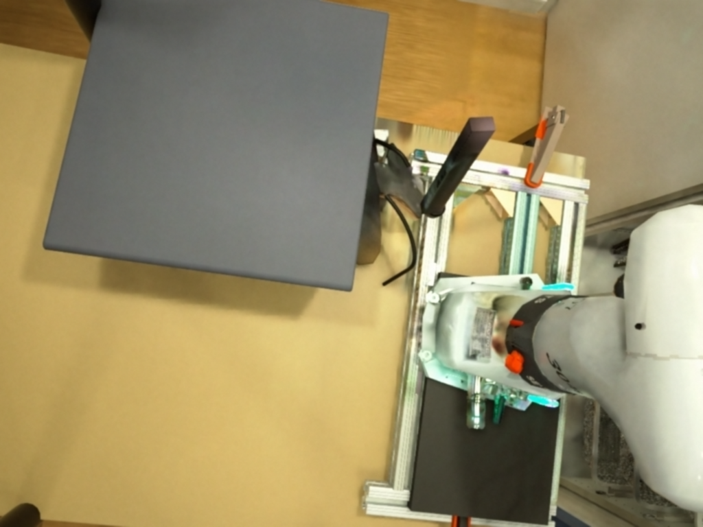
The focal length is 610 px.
Determine whether pixel column 394, row 88 or the dark grey box at pixel column 281, row 106 is closer to the camera. -> the dark grey box at pixel column 281, row 106
Determine whether pixel column 378, row 419 or pixel column 84, row 31 is closer to the camera. -> pixel column 84, row 31
From the camera, how far is pixel column 469, row 206? Don't use digits. -> ninety-one centimetres
What's the distance from my viewpoint to pixel column 101, row 465? Don't use digits. -> eighty centimetres
Is the separation between pixel column 534, row 397 and the camera under 200 centimetres? Return a boolean. -> true
Could you check if pixel column 68, row 368 is closer to the camera than 40 centimetres? Return a boolean. -> false
